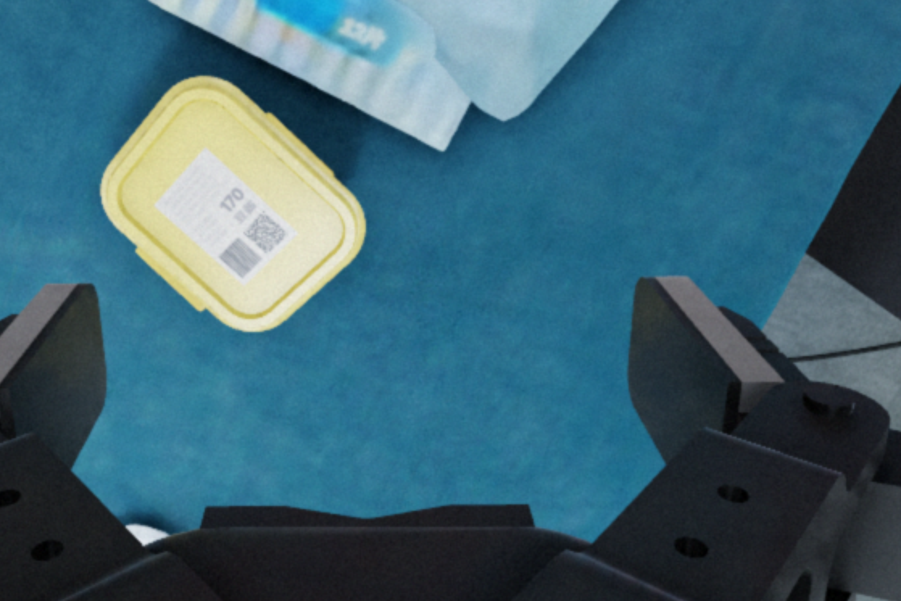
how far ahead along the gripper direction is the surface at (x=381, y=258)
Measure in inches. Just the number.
10.1
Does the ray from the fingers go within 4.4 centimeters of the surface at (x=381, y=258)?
no
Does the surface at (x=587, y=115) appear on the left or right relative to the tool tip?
right
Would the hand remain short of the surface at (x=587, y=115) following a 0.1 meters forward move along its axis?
yes
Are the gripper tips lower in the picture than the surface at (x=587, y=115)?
yes
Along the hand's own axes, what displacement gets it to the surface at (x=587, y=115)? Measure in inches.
3.9 right, 0.7 down, 10.1 forward
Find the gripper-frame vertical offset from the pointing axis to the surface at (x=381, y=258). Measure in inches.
3.4 down
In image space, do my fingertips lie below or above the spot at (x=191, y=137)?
below
